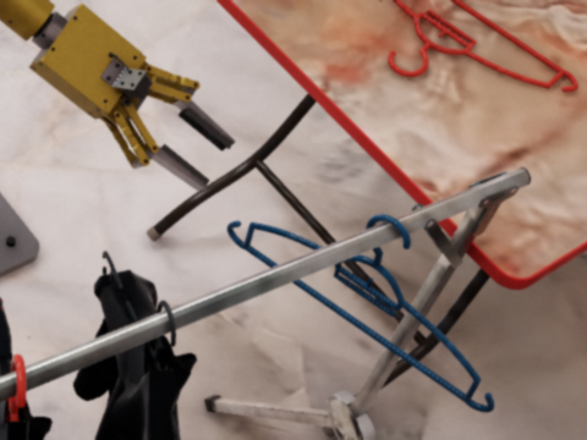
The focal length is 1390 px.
How much farther the empty red hanger at (433, 22) is than the metal clothes rack at (494, 188) from the camera: 0.32 metres.
Along the camera's viewing axis, the blue hanger at (437, 378) is 1.61 metres out.
Measured from the camera, pixel (411, 229) is 1.51 metres away.
Depth-wise, of pixel (461, 7) and pixel (427, 230), the nearer is pixel (427, 230).
In the depth comparison of pixel (350, 410) and pixel (38, 430), the closer one is pixel (38, 430).
